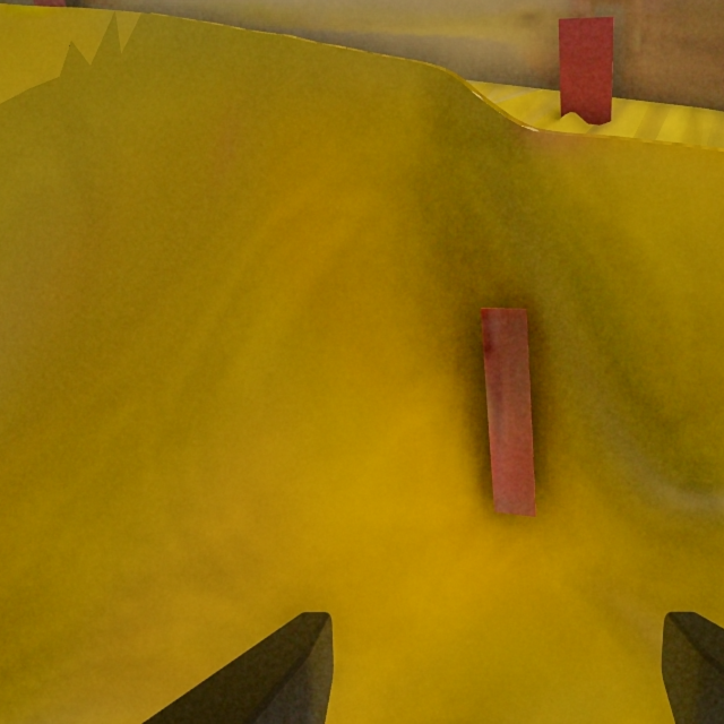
> The small red scrap at [583, 63], length end to end?
1.9 centimeters
> Any idea how far the small red scrap at [583, 63] is from the reddish strip at [500, 399]?
6.9 centimeters
> From the camera, how far is the small red scrap at [583, 63]?
12.8 centimeters
